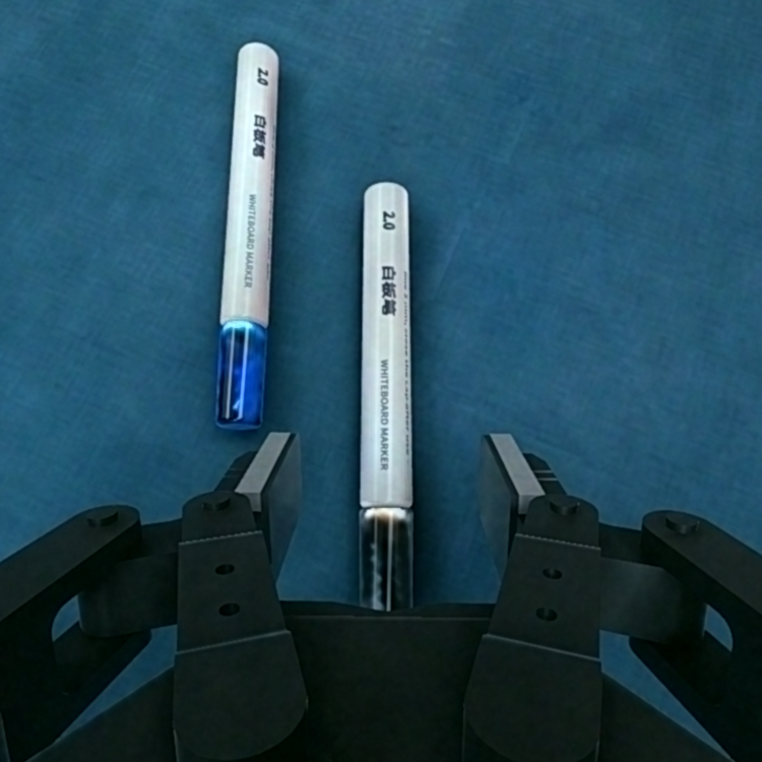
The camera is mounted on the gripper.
- the white marker at pixel [381, 309] real width: 15 mm
- the white marker at pixel [381, 309] estimated length: 106 mm
- the white marker at pixel [381, 309] depth estimate: 194 mm
